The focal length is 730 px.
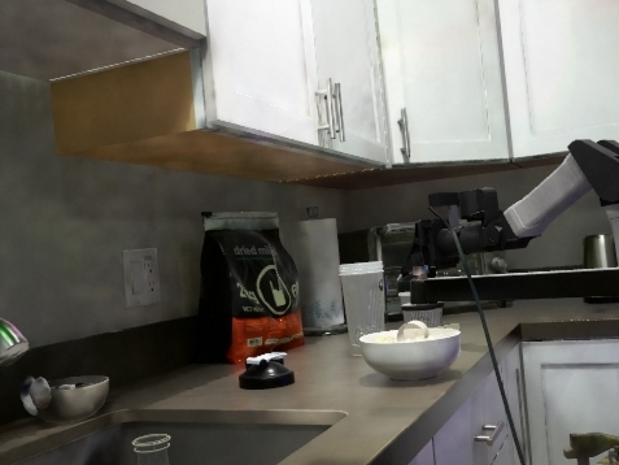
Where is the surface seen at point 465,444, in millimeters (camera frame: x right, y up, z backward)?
(251, -343, -1180)

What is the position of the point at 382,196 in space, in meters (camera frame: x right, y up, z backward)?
(0.260, 0.128, -2.625)

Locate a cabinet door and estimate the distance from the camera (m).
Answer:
(256, 50), 1.319 m

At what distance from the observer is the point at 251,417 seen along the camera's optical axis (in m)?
1.044

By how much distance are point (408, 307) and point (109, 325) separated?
2.467 feet

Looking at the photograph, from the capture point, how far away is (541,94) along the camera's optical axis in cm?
211.3

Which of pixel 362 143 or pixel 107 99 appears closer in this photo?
pixel 107 99

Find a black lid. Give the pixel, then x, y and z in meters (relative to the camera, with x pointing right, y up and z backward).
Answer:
(271, 366), at (-0.064, -0.227, -1.220)

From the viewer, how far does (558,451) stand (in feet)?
5.888

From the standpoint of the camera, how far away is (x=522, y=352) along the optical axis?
1821 millimetres

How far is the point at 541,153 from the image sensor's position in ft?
6.915

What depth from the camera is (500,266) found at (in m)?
2.180

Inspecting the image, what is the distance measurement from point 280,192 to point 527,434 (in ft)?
3.047

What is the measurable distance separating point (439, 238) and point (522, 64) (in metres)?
0.914

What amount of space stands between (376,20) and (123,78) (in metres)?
1.007

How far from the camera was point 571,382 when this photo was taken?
1.783 meters

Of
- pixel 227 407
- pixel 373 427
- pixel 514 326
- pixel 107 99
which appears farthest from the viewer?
pixel 514 326

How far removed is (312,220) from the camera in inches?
74.85

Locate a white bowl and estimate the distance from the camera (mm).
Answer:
(427, 360), 1121 mm

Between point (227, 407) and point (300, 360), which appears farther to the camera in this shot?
point (300, 360)
